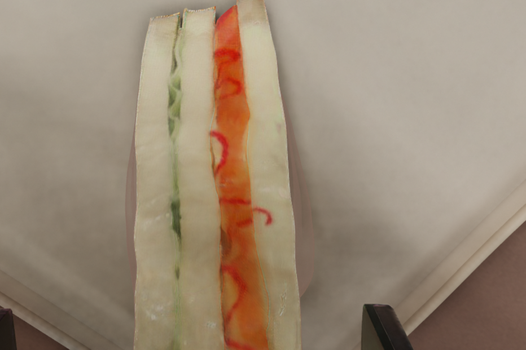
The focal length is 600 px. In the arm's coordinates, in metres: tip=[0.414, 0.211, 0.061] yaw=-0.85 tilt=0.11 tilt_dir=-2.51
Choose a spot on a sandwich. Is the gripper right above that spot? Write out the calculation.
Sandwich: pixel (195, 263)
Spot straight below the gripper: (193, 299)
Error right in the image ≈ 0.000 m
Error up in the image ≈ 0.008 m
Image right, in the arm's axes = (cos(yaw), sin(yaw)) = (cos(-0.85), sin(-0.85)) = (0.660, -0.751)
Image up, in the arm's axes = (-sin(yaw), cos(yaw)) = (0.751, 0.660)
Move = error right × image right + error up × image up = 0.000 × (0.660, -0.751) + 0.008 × (0.751, 0.660) = (0.006, 0.005) m
Target = tip + move = (0.414, 0.211) + (0.006, 0.005) = (0.420, 0.216) m
Distance to move = √(0.006² + 0.005²) = 0.008 m
Lined up (within 0.02 m)? 0.008 < 0.02, so yes
